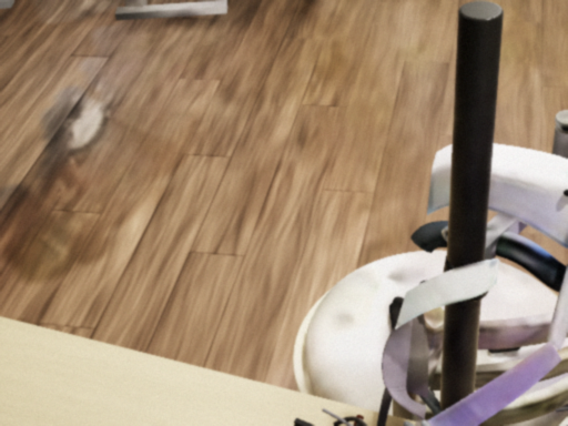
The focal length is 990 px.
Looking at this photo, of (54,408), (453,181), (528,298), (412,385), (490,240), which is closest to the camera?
(453,181)

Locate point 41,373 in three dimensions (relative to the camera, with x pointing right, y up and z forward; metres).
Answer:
(-0.289, -0.191, 1.176)

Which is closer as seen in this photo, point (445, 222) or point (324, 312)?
point (445, 222)

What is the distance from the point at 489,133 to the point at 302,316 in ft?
5.333

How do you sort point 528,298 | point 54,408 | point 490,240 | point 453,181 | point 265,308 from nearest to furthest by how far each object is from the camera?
point 453,181 < point 490,240 < point 54,408 < point 528,298 < point 265,308

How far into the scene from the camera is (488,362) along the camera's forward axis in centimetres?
138.0

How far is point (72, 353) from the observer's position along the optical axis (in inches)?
47.24

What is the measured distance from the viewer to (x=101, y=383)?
1157mm

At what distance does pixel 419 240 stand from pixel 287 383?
4.422 feet

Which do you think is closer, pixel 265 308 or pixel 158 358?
pixel 158 358

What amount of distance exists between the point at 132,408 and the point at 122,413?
0.012m

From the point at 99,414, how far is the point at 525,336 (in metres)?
0.483

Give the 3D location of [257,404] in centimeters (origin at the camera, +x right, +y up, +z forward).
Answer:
(-3.0, -21.7, 111.6)

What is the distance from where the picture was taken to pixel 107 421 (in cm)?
111.0

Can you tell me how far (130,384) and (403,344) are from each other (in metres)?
0.364

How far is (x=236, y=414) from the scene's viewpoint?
110.6 cm

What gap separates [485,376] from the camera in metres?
1.130

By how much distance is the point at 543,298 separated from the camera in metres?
1.481

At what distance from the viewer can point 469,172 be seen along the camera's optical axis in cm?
84.6

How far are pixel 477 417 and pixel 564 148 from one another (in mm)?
286

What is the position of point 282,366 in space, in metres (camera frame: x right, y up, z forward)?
(-0.004, -0.356, 2.287)

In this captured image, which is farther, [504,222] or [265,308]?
[265,308]

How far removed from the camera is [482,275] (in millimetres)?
863
